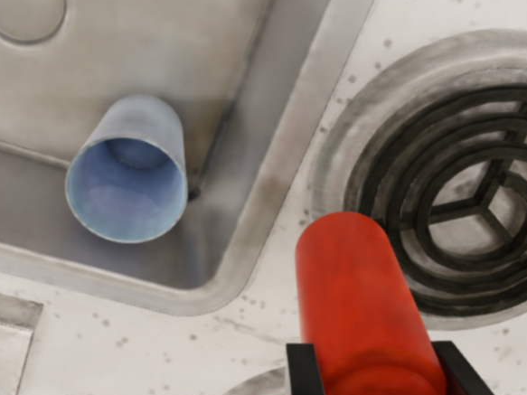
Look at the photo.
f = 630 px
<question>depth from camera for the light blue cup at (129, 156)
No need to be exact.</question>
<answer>12 inches.</answer>
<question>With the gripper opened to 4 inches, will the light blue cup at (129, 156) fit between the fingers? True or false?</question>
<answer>True.</answer>
